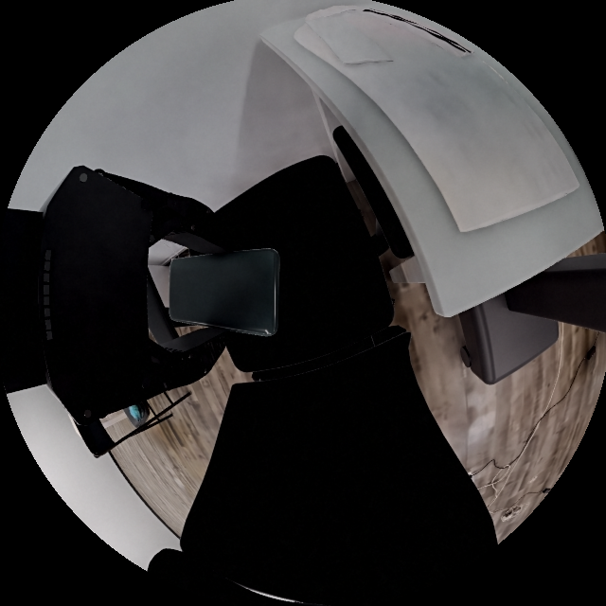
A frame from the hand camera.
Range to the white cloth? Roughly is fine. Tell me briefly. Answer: The distance between the lens and the white cloth is 4 inches.
